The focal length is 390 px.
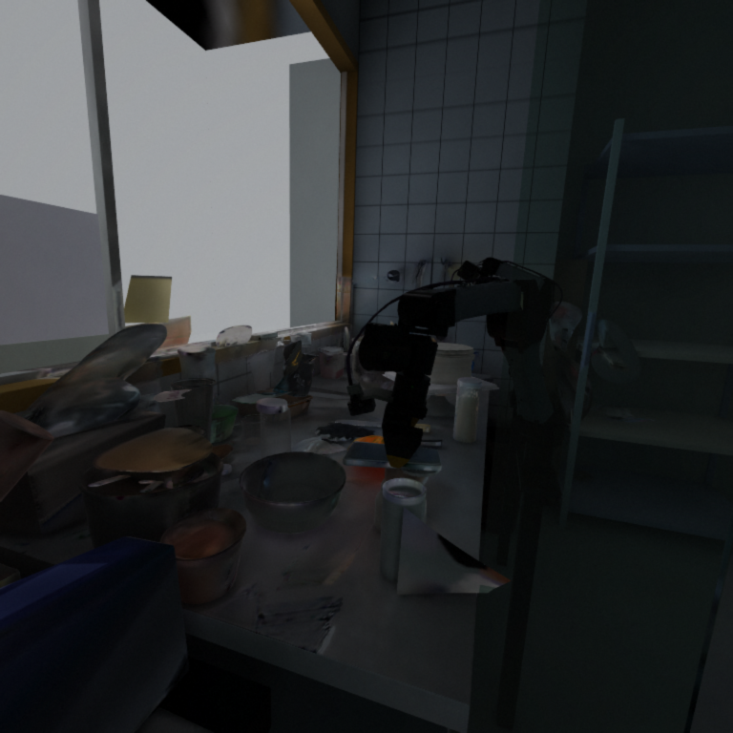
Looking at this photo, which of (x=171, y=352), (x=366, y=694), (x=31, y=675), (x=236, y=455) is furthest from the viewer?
(x=171, y=352)

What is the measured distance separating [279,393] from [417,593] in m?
0.769

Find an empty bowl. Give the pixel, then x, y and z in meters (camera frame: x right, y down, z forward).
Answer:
(289, 482), at (-0.155, 0.233, 0.792)

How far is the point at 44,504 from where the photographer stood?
634mm

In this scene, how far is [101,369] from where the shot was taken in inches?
29.05

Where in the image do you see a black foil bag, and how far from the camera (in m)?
(297,369), 1.248 m

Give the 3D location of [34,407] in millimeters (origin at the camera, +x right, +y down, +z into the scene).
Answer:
(-541, 66, 643)

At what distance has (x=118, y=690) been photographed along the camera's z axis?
0.382 metres

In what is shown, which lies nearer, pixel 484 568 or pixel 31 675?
pixel 31 675

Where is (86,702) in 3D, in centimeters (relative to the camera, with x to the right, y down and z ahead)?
(-25.0, 30.0, 35.1)

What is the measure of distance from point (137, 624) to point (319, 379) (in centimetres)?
144.9

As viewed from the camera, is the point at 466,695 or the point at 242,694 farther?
the point at 242,694

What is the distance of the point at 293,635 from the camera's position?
47.8 cm

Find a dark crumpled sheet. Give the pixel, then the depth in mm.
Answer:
(343, 434), 1102 mm

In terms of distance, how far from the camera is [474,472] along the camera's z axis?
92.9 cm

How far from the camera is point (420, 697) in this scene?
42.0 centimetres

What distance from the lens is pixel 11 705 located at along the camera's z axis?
0.967ft

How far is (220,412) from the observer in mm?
1080

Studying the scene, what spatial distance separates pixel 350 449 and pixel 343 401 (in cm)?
79.4

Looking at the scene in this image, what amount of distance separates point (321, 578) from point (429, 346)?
379 millimetres
